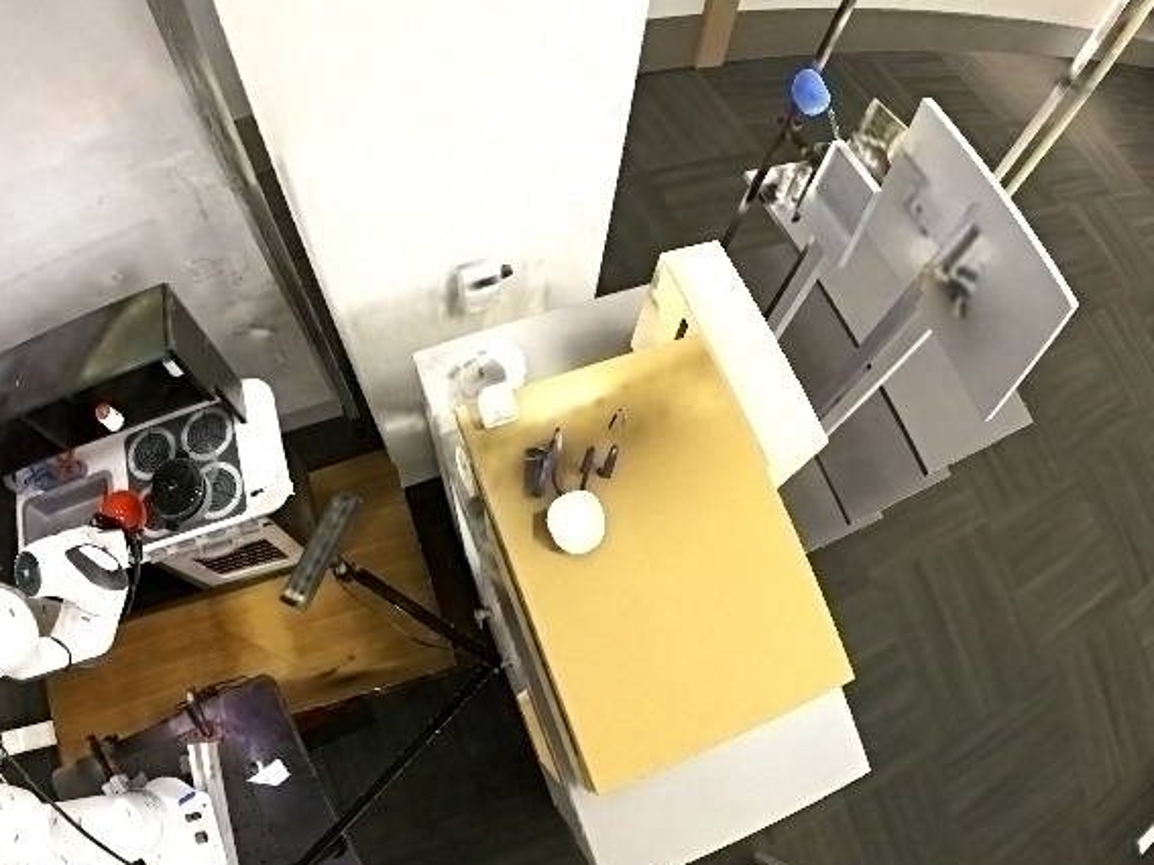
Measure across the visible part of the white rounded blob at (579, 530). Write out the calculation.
True size ≈ 6.7 cm
Endpoints: (567, 494), (586, 551)
Apparent size = √((586 - 567)² + (551 - 494)²) = 60 px
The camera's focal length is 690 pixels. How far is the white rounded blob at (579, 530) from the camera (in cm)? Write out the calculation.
Depth = focal length × true size / apparent size = 690 × 6.7 / 60 = 77.0 cm
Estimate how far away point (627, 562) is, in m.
0.759
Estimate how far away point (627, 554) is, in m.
0.762
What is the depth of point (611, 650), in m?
0.731
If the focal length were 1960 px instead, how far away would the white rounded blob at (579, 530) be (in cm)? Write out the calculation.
Depth = focal length × true size / apparent size = 1960 × 6.7 / 60 = 218.9 cm
